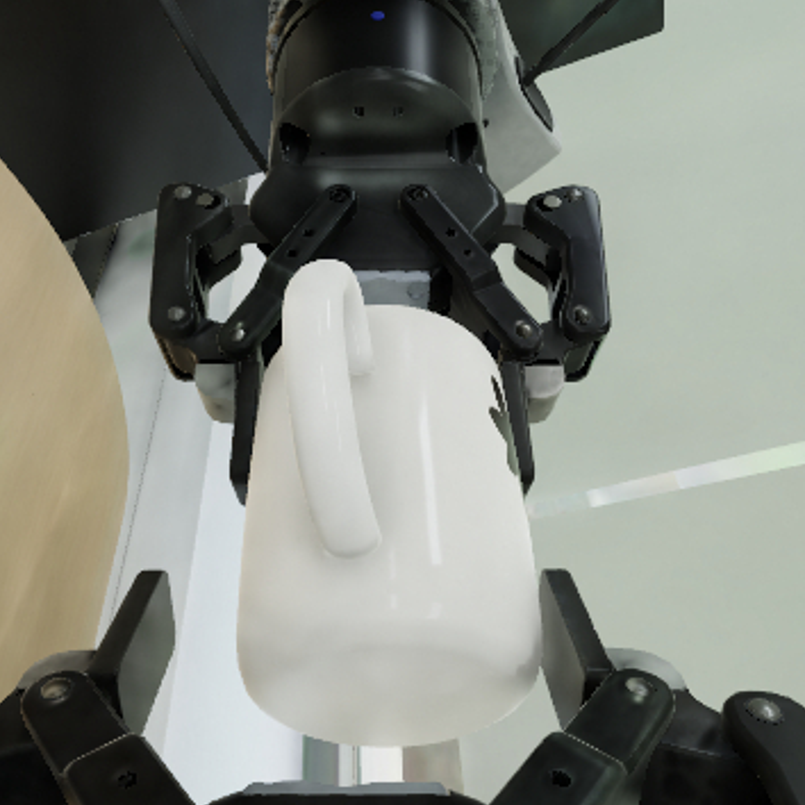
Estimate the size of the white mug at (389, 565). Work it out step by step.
Actual size ≈ 10.8 cm
Endpoints: (389, 304), (389, 748)
Size in pixels = 748 − 304 = 444 px
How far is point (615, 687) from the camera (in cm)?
12.2
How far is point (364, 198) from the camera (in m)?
0.231
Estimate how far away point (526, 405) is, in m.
0.199
